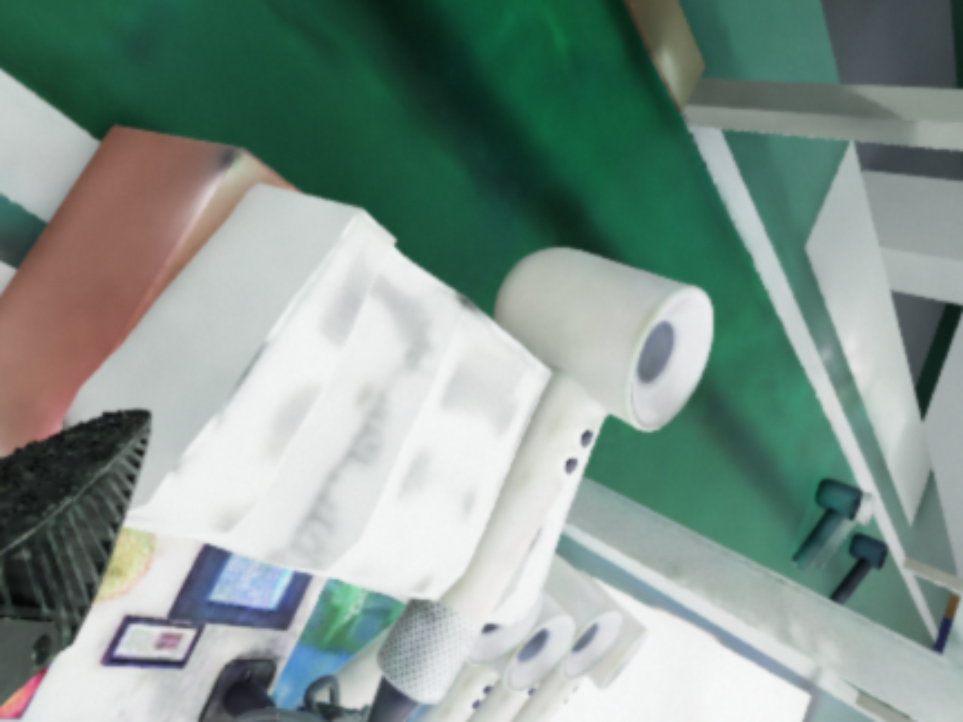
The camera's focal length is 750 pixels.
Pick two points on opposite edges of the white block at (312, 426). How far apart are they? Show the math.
Real size ≈ 18.6 cm
Opposite edges: (160, 296), (469, 560)
Apparent size = √((469 - 160)² + (560 - 296)²) = 406 px
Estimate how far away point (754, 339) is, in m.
1.157
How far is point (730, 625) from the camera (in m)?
1.345
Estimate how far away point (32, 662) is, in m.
0.123
